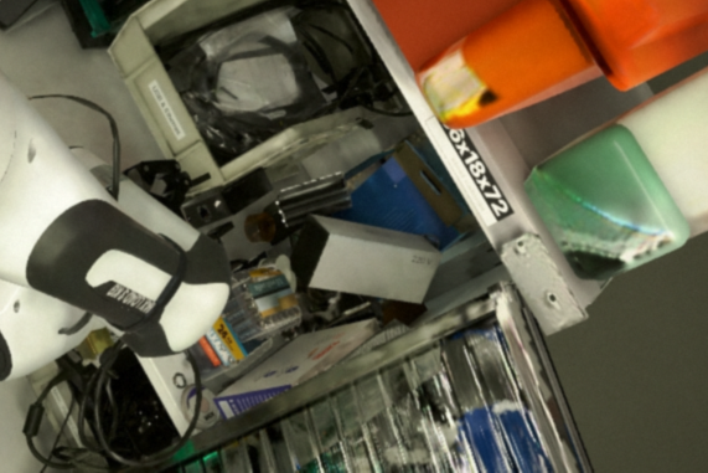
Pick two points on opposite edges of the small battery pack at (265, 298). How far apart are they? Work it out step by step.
Physical size ≈ 7.3 cm
Edges: (224, 315), (291, 289)
Size in the image = √((291 − 224)² + (315 − 289)²) = 72 px
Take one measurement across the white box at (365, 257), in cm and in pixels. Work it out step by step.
Physical size ≈ 7.6 cm
Edges: (359, 294), (372, 225)
Size in the image = √((372 − 359)² + (294 − 225)²) = 70 px
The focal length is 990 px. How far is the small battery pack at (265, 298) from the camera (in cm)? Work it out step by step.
Distance = focal length × physical size / size in the image = 990 × 7.3 / 72 = 100.4 cm
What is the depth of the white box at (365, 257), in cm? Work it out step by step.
Distance = focal length × physical size / size in the image = 990 × 7.6 / 70 = 107.5 cm
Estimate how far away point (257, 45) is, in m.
1.186
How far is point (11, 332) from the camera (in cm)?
70.6
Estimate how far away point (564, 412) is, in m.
0.682
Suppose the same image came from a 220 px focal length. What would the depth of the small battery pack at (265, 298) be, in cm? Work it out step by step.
Distance = focal length × physical size / size in the image = 220 × 7.3 / 72 = 22.3 cm
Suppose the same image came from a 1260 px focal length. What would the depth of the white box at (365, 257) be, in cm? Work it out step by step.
Distance = focal length × physical size / size in the image = 1260 × 7.6 / 70 = 136.8 cm
